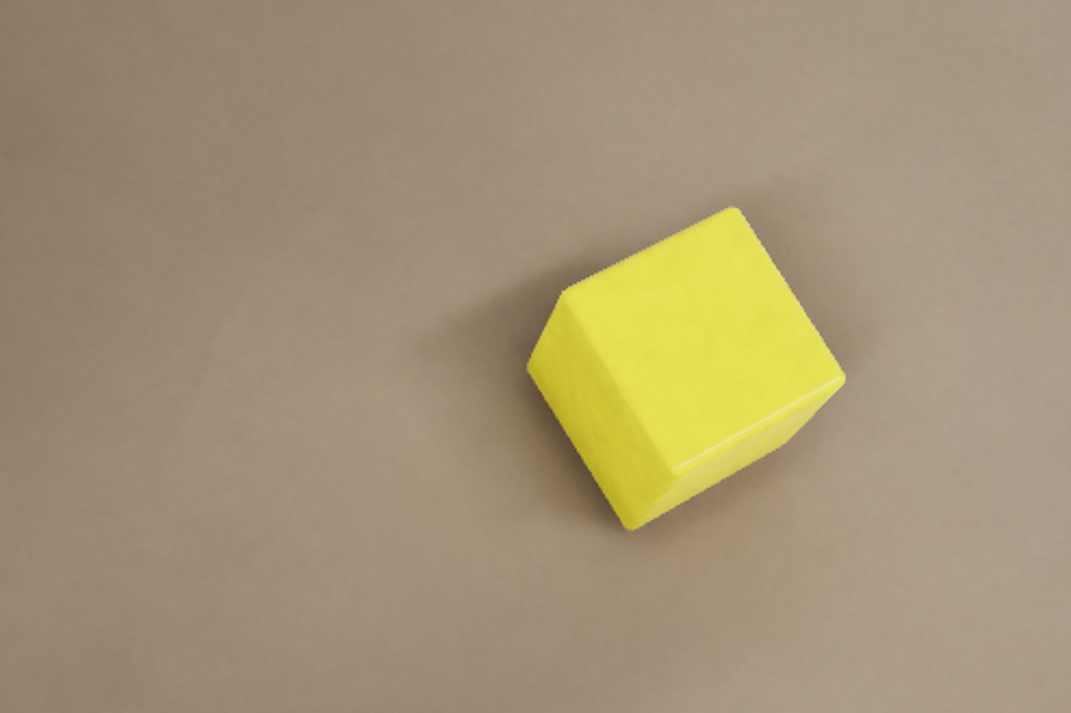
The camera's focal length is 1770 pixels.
* **the yellow block at pixel x=703, y=308 est. width:** 2.6 in
* **the yellow block at pixel x=703, y=308 camera depth:** 15.9 in
